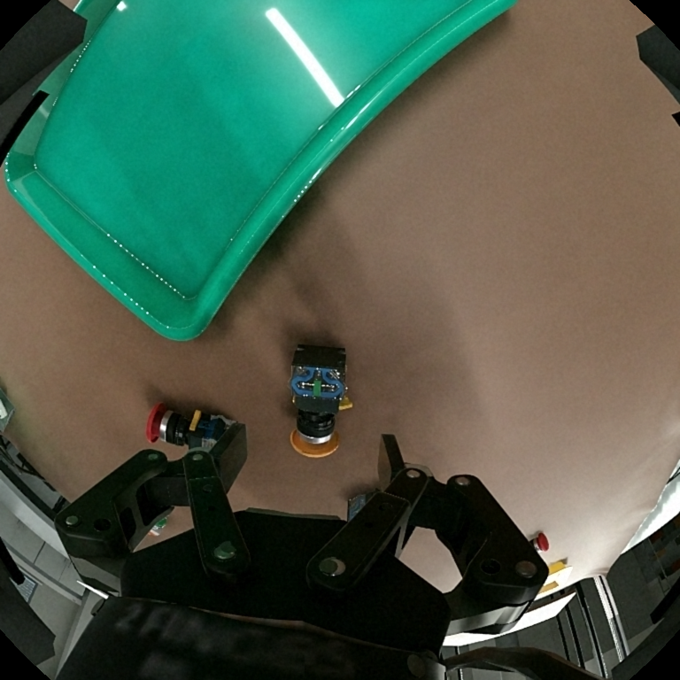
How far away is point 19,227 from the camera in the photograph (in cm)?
16.5

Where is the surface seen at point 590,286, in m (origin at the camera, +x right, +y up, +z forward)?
(0.198, 0.042, 0.185)

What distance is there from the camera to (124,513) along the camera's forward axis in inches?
3.10

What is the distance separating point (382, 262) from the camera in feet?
0.61

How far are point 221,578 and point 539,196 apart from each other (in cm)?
24.3

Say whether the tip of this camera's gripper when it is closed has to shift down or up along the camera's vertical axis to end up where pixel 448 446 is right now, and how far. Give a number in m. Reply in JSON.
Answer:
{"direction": "down", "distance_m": 0.045}

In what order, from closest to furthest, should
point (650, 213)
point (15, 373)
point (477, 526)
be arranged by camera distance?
point (477, 526) < point (650, 213) < point (15, 373)

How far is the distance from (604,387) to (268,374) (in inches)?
12.88

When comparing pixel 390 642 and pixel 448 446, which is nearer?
pixel 390 642

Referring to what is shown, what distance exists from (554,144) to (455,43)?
3.77 inches

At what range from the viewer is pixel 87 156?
0.14 metres

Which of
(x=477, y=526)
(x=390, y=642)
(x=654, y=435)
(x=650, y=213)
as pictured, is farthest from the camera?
(x=654, y=435)

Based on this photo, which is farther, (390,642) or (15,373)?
(15,373)

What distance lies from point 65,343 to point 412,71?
36.2 centimetres

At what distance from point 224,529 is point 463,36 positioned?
0.23m

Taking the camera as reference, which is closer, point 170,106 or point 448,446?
point 170,106

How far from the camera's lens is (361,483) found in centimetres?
29.3

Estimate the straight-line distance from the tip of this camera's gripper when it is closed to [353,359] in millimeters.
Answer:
79

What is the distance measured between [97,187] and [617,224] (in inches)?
15.52

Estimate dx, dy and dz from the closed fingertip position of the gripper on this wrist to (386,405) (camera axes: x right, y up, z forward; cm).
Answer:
(5.1, 0.3, 8.3)

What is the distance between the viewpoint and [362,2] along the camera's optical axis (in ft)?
0.33

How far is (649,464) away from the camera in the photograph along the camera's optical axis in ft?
1.04

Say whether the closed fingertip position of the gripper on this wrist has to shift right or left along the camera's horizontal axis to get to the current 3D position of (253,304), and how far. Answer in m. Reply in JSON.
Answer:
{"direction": "left", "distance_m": 0.045}

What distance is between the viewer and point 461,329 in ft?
0.68

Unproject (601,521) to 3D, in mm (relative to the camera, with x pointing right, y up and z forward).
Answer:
(562, -389, 406)

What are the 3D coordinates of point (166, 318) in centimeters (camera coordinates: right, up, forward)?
(-11.6, 1.5, 18.3)

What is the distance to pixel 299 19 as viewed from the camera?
0.11 meters
